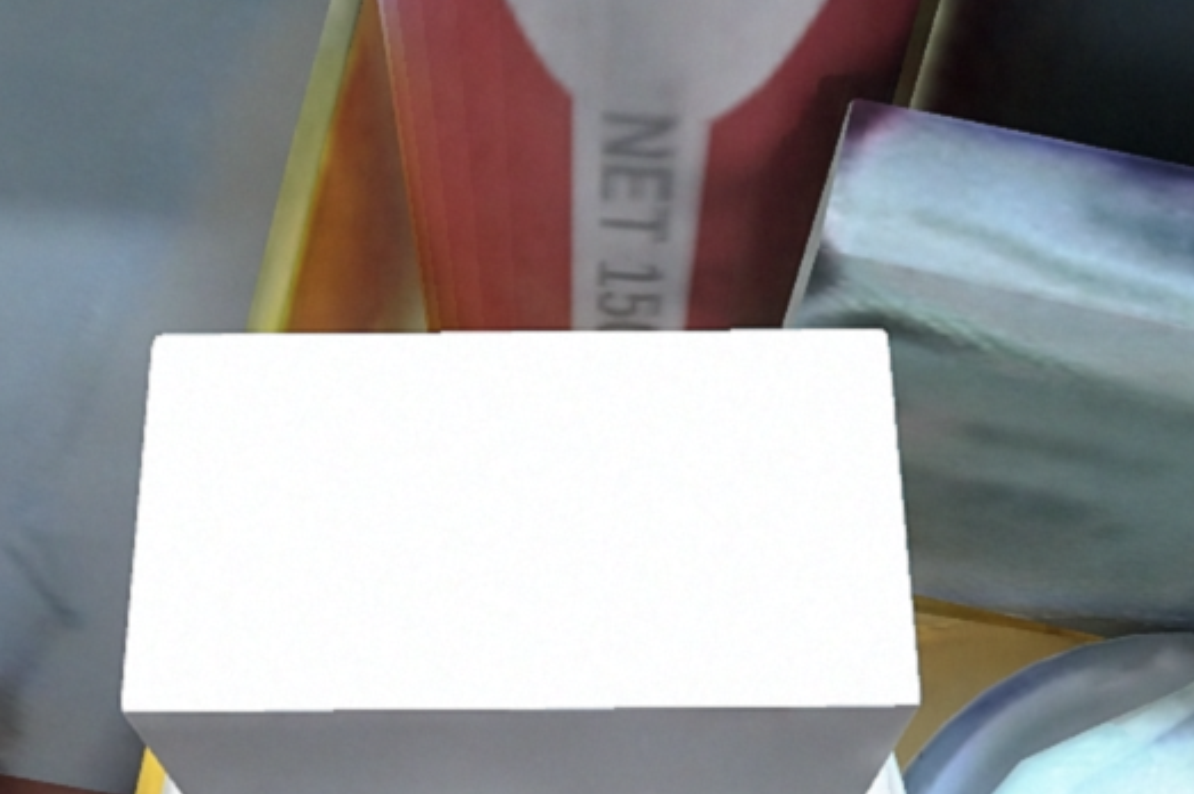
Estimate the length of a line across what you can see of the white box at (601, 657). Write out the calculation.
True size ≈ 4.3 cm
Edge pixels: (125, 661), (917, 655)
Size in pixels = √((917 - 125)² + (661 - 655)²) = 792 px
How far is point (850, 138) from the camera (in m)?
0.171
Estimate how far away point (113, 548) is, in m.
0.604
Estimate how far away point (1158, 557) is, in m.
0.208
